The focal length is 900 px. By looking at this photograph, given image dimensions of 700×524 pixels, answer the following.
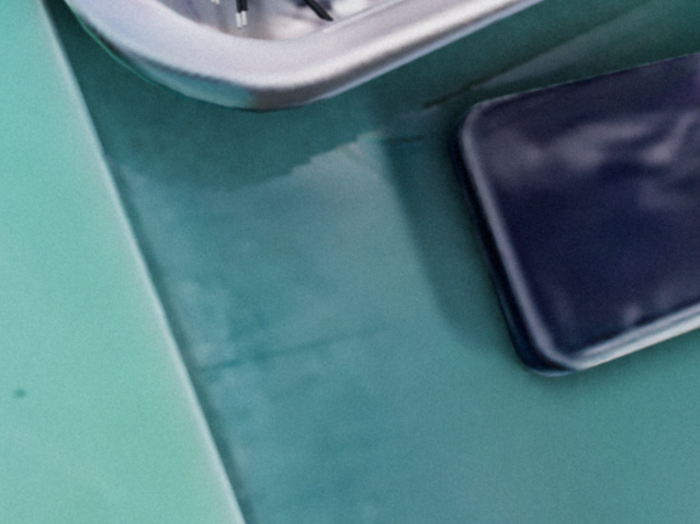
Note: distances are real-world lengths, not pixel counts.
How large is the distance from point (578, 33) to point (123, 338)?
5.94 inches

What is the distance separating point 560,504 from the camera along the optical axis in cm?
22.2

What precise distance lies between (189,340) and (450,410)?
65mm

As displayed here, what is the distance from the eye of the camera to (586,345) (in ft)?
0.728

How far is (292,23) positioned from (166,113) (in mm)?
39

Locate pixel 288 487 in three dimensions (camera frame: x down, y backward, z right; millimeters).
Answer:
(51, -202, -14)

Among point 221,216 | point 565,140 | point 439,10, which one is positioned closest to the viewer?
point 439,10

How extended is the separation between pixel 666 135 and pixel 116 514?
0.169m

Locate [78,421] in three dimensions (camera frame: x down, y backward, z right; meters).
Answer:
(0.033, -0.186, -0.056)

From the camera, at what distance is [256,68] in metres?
0.168

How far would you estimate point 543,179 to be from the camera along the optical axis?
22.8cm

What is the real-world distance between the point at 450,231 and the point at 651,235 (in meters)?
0.054

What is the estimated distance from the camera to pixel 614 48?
0.257 metres

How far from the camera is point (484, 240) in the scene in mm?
225

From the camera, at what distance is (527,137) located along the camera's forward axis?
0.752ft

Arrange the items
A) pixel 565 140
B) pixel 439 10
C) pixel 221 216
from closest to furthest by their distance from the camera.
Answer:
1. pixel 439 10
2. pixel 221 216
3. pixel 565 140

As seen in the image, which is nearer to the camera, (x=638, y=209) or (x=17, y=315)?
(x=17, y=315)

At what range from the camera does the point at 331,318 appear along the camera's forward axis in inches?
8.43

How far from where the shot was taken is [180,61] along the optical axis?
0.163 m

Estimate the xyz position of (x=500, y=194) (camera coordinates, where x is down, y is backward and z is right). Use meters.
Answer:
(-0.017, -0.223, 0.037)

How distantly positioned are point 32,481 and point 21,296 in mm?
38
